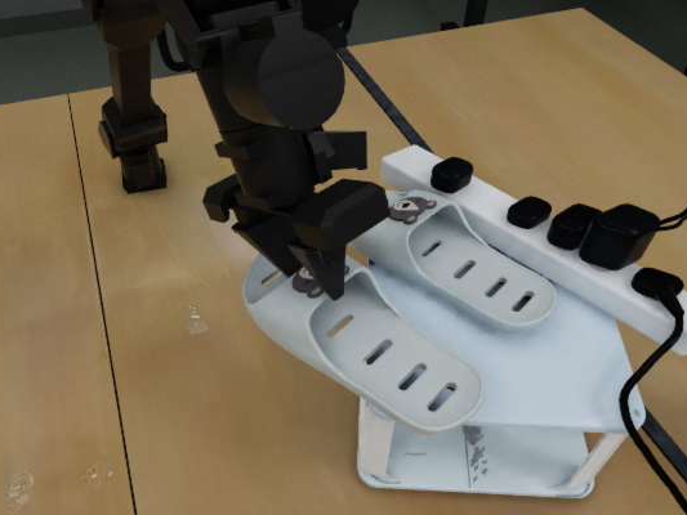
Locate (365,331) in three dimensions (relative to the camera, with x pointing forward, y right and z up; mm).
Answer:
(512, 19, -64)

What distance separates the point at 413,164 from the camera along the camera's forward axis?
2.232 ft

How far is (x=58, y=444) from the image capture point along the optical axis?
635 mm

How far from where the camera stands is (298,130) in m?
0.443

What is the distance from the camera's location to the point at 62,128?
1.029 meters

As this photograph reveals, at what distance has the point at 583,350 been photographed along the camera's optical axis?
54.7cm

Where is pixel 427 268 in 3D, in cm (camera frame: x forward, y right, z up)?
(59.6, 8.5, -1.1)

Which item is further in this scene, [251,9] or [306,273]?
[306,273]

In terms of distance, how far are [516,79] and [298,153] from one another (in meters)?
0.879

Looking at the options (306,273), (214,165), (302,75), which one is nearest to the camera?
(302,75)

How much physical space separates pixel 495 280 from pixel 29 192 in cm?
72.3

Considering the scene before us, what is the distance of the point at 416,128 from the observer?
3.466ft

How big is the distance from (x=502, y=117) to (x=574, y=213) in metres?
0.553

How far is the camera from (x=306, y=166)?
1.480ft

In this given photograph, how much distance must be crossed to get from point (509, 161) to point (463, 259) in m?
0.452

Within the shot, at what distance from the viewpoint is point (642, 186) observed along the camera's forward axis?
959 millimetres

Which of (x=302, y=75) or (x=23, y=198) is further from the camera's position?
(x=23, y=198)
